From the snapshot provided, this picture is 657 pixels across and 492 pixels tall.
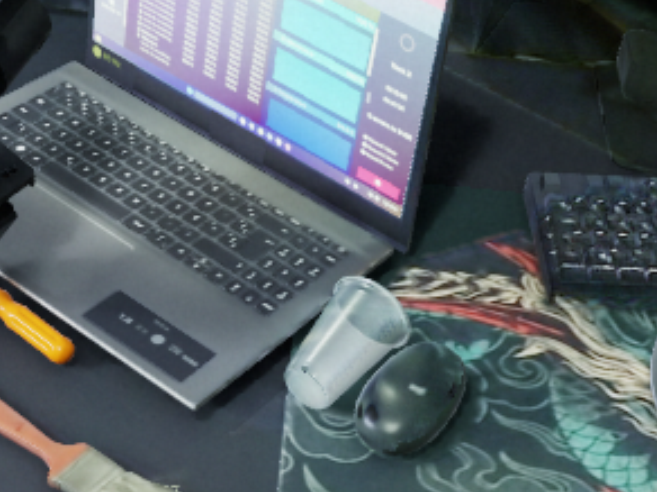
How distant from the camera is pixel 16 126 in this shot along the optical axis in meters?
1.163

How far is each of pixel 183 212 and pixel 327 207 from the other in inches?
4.78

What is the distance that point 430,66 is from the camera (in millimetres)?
1011

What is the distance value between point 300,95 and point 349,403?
0.262 metres

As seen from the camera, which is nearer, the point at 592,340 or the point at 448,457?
the point at 448,457

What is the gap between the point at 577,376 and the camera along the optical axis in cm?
103.9

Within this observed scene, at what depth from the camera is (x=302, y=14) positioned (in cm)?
107.0

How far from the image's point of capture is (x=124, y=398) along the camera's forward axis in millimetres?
986

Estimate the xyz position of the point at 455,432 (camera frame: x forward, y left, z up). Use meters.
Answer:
(0.987, -0.092, -0.135)

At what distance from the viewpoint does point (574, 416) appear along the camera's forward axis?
1008mm

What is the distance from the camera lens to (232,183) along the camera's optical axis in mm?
1131

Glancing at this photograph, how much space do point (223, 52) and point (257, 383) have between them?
0.295 metres

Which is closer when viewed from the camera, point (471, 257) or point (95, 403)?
point (95, 403)

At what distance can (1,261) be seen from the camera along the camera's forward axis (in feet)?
3.410

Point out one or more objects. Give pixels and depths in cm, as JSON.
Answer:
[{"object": "open grey laptop", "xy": [266, 3], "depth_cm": 108.9}, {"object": "pink handled paintbrush", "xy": [84, 466], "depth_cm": 92.3}, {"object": "orange handled screwdriver", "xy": [23, 317], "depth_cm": 100.9}, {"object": "clear plastic cup", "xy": [361, 338], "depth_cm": 97.6}]

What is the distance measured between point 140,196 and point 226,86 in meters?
0.124

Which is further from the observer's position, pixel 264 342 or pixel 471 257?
pixel 471 257

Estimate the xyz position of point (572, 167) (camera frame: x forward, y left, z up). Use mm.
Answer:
(1231, -222, 71)
